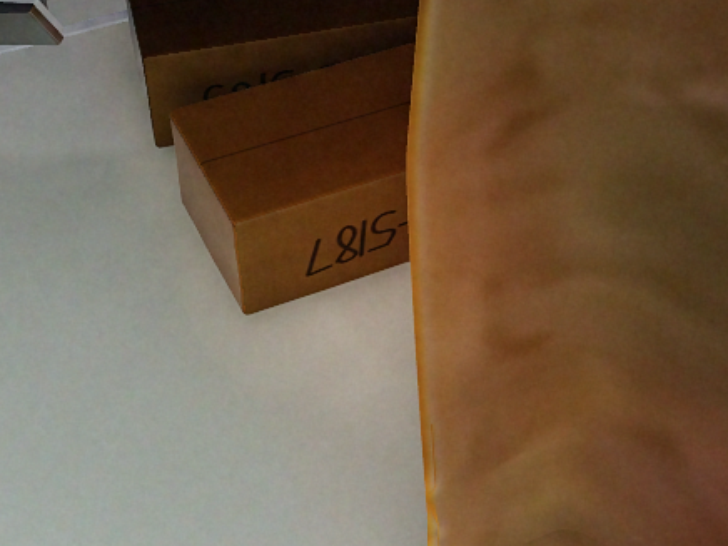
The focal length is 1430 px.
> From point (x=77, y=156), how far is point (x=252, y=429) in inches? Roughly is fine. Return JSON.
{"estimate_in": 8}
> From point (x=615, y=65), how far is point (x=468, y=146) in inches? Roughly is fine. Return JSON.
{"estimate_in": 2}
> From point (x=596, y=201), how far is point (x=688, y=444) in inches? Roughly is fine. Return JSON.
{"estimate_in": 4}
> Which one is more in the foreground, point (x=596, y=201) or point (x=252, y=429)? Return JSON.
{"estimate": "point (x=596, y=201)"}
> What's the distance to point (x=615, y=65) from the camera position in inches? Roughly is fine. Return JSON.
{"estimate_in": 15}
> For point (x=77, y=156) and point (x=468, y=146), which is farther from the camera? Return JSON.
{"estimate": "point (x=77, y=156)"}
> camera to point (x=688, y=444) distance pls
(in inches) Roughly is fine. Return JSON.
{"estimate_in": 18}
